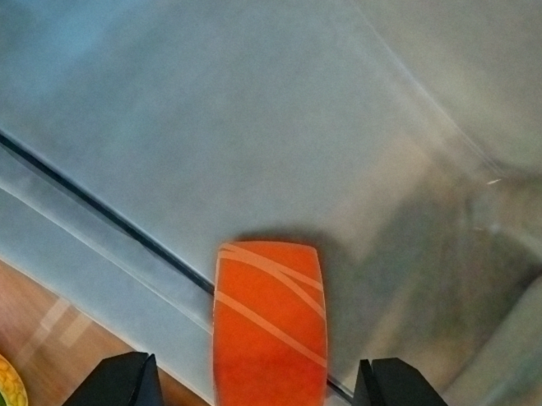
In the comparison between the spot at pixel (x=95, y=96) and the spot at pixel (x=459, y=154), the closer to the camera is the spot at pixel (x=95, y=96).
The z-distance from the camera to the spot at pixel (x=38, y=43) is 0.079 meters.
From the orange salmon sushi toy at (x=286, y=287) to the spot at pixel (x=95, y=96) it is 0.065 meters.
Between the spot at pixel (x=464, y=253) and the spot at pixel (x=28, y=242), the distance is 0.134 meters.
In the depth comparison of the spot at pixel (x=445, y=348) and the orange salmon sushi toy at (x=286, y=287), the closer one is the orange salmon sushi toy at (x=286, y=287).
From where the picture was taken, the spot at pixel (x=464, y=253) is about 0.134 meters away.
